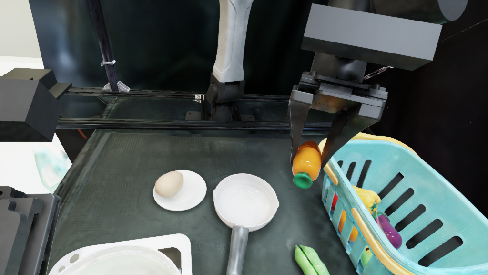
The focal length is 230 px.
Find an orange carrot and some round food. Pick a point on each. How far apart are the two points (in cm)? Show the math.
Orange carrot: at (304, 158), depth: about 28.3 cm
Round food: at (169, 182), depth: about 41.6 cm
Gap in the image plane: about 21.4 cm
Depth gap = 41.6 - 28.3 = 13.3 cm
Distance = sqrt(gap in the image plane^2 + depth gap^2) = sqrt(21.4^2 + 13.3^2) = 25.2 cm
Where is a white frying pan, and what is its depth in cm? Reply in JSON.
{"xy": [255, 196], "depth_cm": 46.7}
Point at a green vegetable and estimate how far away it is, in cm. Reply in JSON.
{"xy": [300, 259], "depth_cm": 35.7}
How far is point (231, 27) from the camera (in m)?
0.474
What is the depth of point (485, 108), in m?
0.421
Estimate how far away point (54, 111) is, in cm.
13.8
